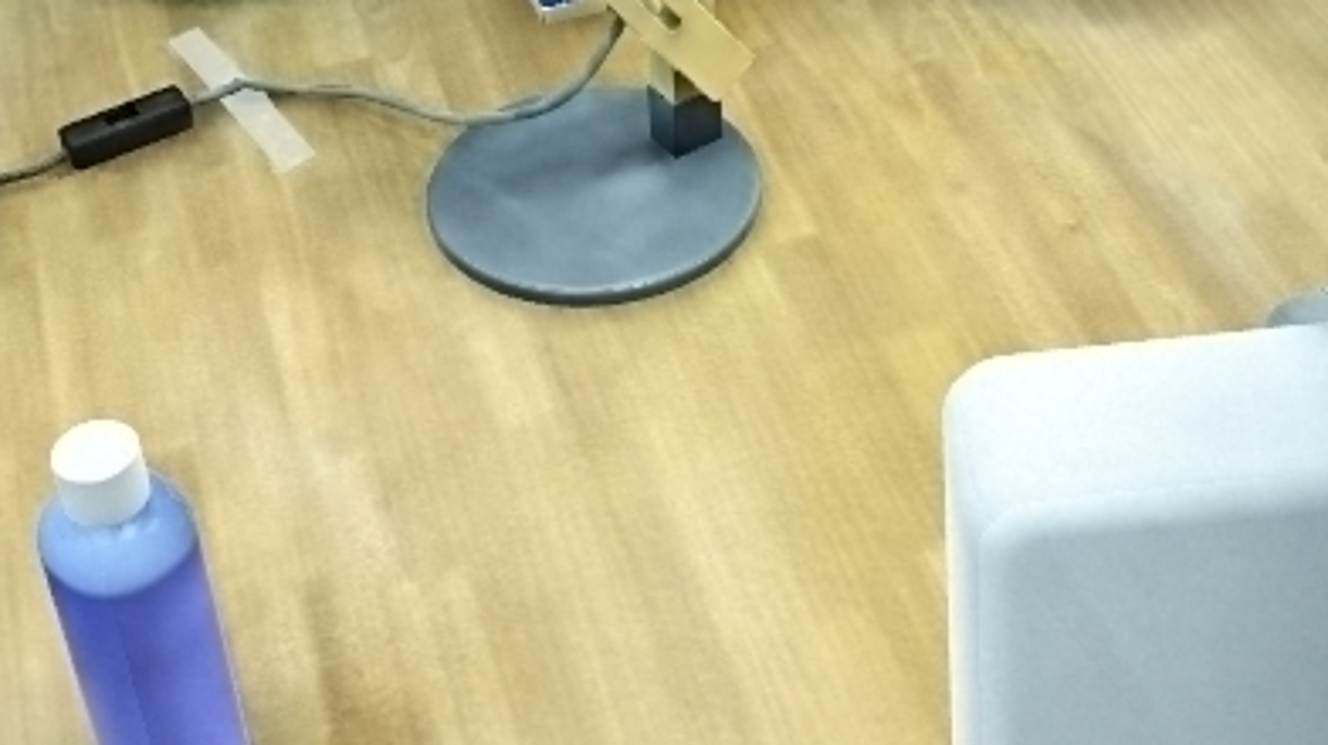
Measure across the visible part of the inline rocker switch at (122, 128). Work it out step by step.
Actual span ≈ 6.0 cm
Opposite edges: (68, 149), (189, 104)
Span in pixels = sqrt((189 - 68)^2 + (149 - 104)^2) = 129 px
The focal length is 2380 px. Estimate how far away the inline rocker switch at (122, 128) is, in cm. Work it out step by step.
Depth = focal length * actual span / span in pixels = 2380 * 6.0 / 129 = 110.7 cm
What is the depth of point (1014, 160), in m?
1.07
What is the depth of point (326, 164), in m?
1.10
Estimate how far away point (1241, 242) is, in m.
1.01
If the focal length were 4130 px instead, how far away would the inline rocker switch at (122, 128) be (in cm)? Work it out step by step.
Depth = focal length * actual span / span in pixels = 4130 * 6.0 / 129 = 192.1 cm
